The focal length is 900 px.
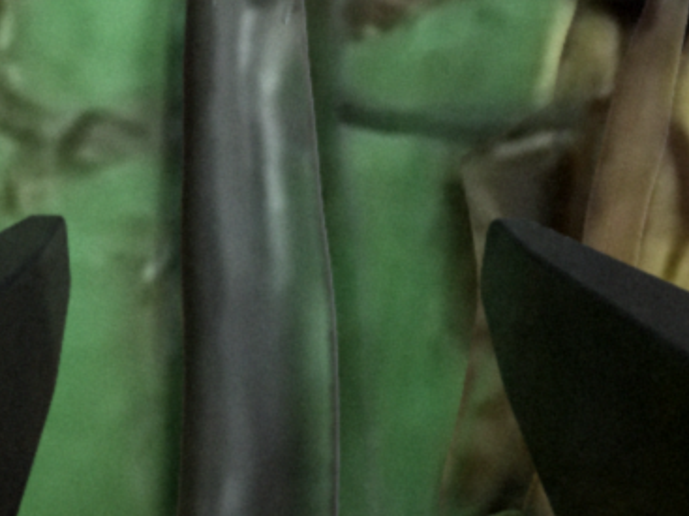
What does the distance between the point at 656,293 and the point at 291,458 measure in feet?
0.31

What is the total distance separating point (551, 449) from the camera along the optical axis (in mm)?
97

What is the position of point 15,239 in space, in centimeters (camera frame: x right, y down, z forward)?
(-3.5, -0.2, 9.3)

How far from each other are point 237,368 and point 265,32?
6.3 centimetres

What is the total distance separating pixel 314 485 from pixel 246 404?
0.02 meters

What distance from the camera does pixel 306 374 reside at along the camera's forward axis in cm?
17.1

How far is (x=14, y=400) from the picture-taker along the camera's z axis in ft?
0.28

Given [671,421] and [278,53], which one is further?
[278,53]

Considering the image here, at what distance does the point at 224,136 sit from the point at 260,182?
11mm

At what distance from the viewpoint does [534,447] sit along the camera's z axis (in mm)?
100

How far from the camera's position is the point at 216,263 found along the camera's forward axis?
16.8 cm

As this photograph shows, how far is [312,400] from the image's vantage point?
0.562 ft

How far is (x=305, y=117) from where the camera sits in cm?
17.5

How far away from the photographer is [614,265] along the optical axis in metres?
0.10

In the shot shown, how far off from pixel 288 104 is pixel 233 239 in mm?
28

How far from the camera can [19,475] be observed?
0.09 meters

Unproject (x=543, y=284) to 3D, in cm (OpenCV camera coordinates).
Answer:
(2.0, 0.3, 9.6)

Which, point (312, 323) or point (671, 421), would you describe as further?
point (312, 323)

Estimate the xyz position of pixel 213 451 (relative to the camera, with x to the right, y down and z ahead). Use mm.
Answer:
(-25, 36, 167)
